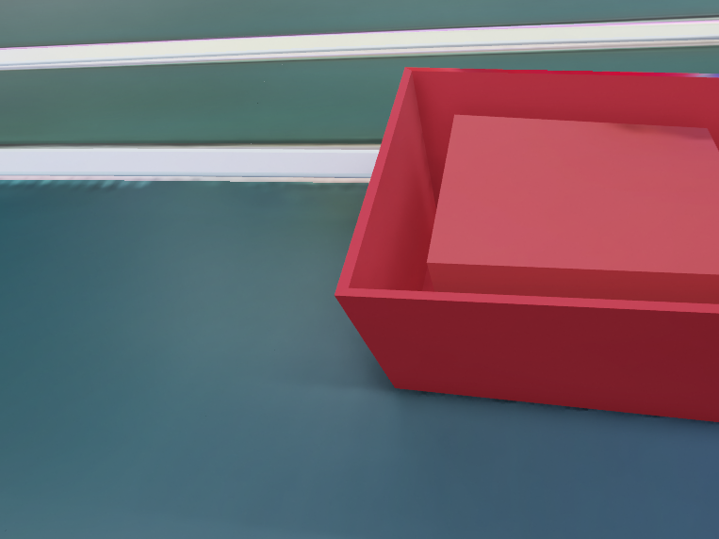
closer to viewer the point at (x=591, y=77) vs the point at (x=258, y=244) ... The point at (x=591, y=77).
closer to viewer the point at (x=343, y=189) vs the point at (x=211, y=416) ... The point at (x=211, y=416).
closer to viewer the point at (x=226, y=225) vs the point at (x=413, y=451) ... The point at (x=413, y=451).
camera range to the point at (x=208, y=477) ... 22.3 centimeters.
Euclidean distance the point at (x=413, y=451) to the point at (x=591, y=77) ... 18.5 centimeters.
